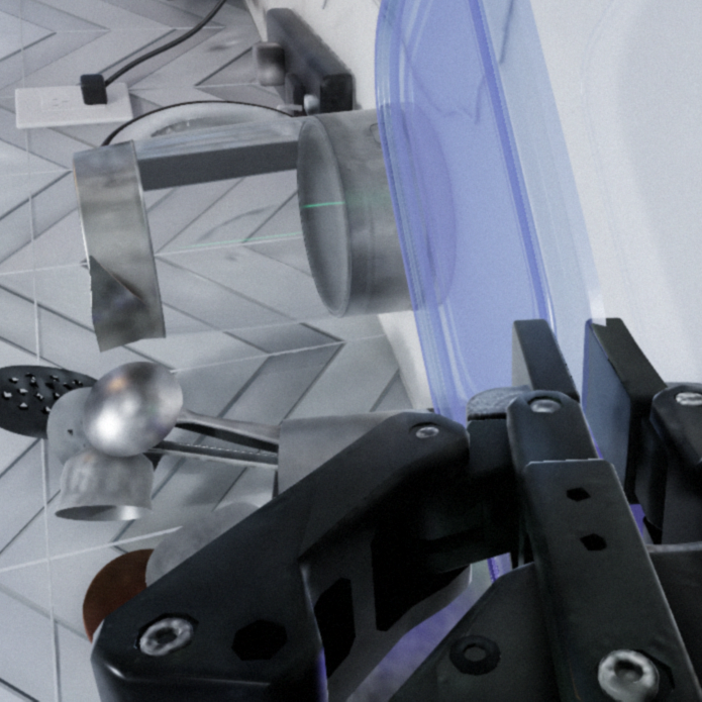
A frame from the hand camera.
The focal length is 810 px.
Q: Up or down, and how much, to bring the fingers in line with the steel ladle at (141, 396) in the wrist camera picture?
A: 16.8 cm down.
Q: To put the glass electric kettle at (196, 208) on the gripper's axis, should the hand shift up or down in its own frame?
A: Down.
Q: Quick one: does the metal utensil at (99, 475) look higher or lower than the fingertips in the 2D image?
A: Lower.
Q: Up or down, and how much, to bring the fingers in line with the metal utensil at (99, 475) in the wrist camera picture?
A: 21.2 cm down.
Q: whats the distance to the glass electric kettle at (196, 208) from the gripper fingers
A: Approximately 38.1 cm.
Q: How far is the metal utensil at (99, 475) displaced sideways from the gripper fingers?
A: 23.4 cm to the left.
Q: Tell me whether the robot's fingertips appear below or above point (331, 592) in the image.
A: Above.
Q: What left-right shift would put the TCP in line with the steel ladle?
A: 20.8 cm to the left.
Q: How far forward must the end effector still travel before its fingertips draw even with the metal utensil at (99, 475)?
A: Approximately 30.1 cm.
